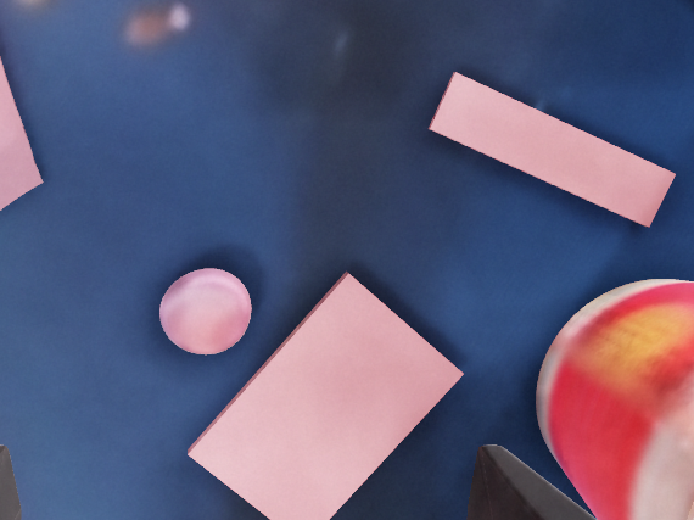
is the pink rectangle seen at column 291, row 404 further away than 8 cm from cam yes
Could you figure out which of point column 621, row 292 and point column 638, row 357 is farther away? point column 621, row 292
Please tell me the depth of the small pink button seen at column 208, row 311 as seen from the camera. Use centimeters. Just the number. 17.1
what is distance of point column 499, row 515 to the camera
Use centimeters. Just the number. 10.3
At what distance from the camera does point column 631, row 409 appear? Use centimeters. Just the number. 14.9
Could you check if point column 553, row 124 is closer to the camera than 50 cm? yes
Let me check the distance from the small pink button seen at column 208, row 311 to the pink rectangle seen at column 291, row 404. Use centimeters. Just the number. 2.9
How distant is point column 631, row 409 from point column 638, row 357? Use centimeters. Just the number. 1.2
